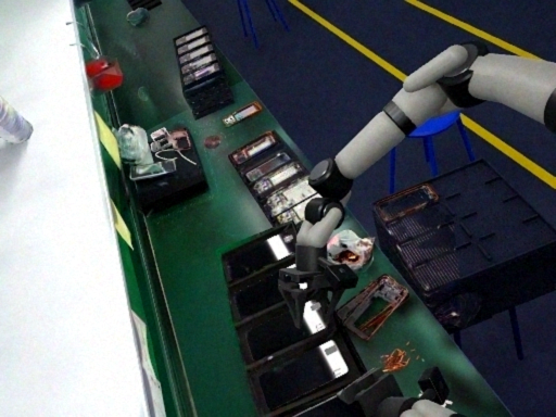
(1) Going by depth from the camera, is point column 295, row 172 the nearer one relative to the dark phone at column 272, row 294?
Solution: no
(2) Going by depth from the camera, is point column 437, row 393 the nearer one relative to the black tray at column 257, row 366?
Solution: yes
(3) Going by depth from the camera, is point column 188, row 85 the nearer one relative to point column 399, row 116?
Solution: no
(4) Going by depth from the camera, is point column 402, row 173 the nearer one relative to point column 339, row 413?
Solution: no
